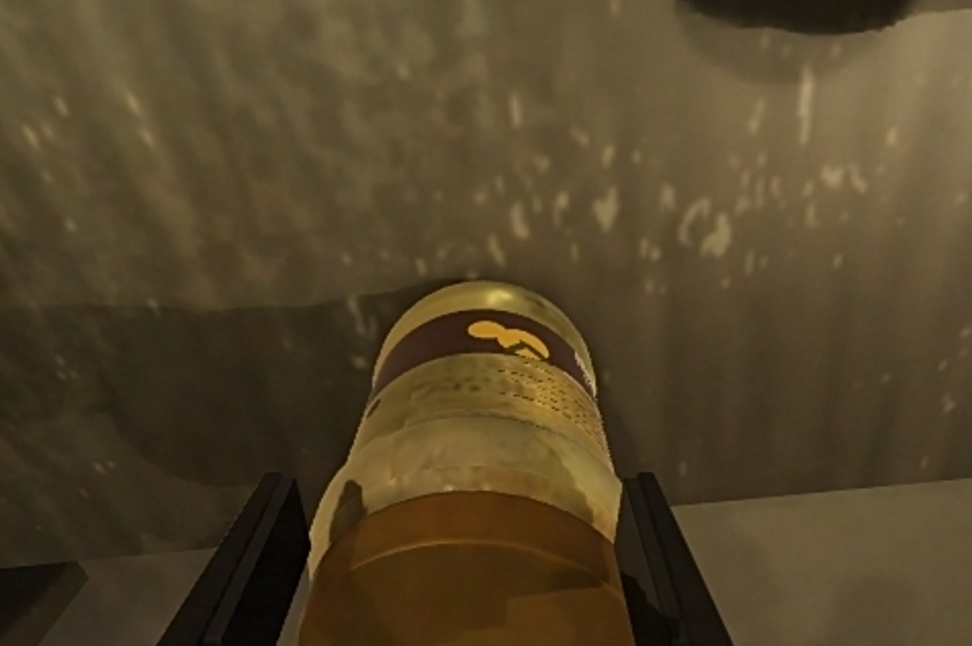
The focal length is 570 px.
Q: Could you estimate how far the spot at <428, 364> is from the fingertips of the gripper? [cm]
A: Around 7.4 centimeters to the spot at <428, 364>.
